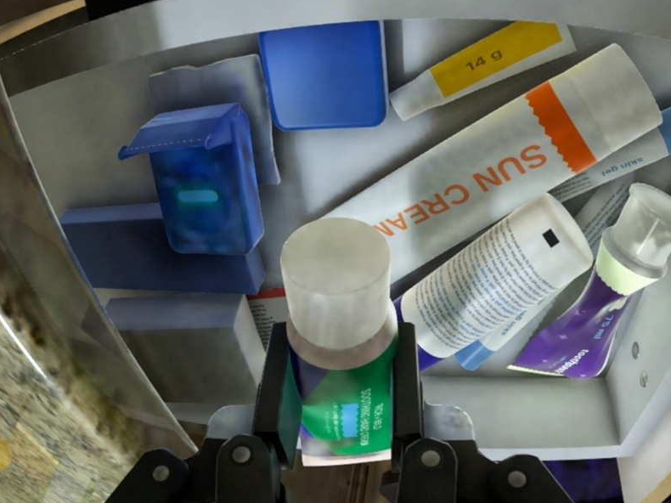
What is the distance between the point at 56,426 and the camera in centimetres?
13.9

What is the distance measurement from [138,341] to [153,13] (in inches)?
6.94

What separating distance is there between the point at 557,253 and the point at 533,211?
0.061 ft

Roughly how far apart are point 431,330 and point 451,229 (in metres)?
0.046

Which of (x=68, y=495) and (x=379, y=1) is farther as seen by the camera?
(x=68, y=495)

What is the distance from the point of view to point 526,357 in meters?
0.232

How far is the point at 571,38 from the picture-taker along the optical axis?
137mm

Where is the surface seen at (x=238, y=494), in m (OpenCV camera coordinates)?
(-0.021, 0.049, 0.082)

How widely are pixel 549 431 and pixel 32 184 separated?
0.873 feet

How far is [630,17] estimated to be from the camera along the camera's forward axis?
90 mm

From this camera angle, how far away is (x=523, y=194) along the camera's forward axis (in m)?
0.156

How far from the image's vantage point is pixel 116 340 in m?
0.141

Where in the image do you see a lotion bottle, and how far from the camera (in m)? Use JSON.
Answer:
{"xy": [442, 308], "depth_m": 0.187}

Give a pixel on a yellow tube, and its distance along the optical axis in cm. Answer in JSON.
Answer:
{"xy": [465, 78], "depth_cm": 14.8}

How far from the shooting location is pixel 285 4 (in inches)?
4.30

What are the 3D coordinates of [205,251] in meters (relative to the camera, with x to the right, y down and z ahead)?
(-0.056, -0.001, 0.192)

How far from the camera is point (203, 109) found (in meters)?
0.169

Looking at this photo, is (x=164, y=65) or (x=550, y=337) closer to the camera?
(x=164, y=65)

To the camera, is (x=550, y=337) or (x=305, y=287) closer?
(x=305, y=287)

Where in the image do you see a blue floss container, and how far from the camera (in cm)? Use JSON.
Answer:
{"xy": [228, 209], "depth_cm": 17.9}
